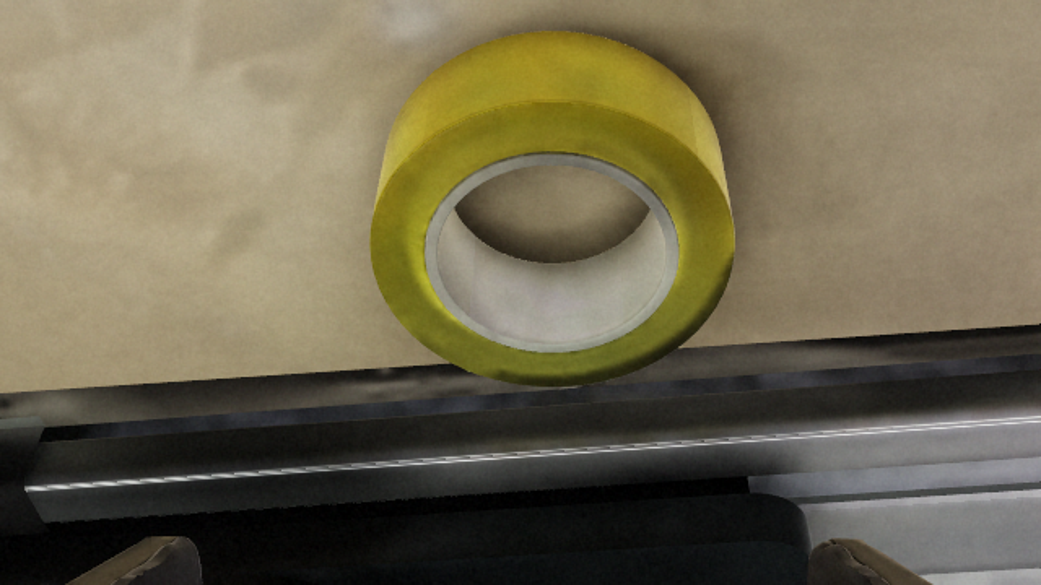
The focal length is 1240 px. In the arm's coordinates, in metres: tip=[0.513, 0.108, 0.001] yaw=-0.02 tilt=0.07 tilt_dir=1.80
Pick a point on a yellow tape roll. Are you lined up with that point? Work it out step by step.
Yellow tape roll: pixel (524, 86)
Spot straight below the gripper: (516, 236)
Offset right in the picture ≈ 0.001 m
Offset up in the picture ≈ 0.033 m
Picture right, in the arm's axes = (cos(yaw), sin(yaw)) = (cos(-0.02), sin(-0.02)) = (1.000, -0.020)
Picture up, in the arm's axes = (-sin(yaw), cos(yaw)) = (0.020, 1.000)
Move = offset right · picture right + offset up · picture up = 0.001 · (1.000, -0.020) + 0.033 · (0.020, 1.000) = (0.002, 0.033) m
New position = tip + move = (0.513, 0.108) + (0.002, 0.033) = (0.515, 0.141) m
Distance to move = √(0.002² + 0.033²) = 0.033 m
Lined up (within 0.02 m)? 0.033 ≥ 0.02, so no
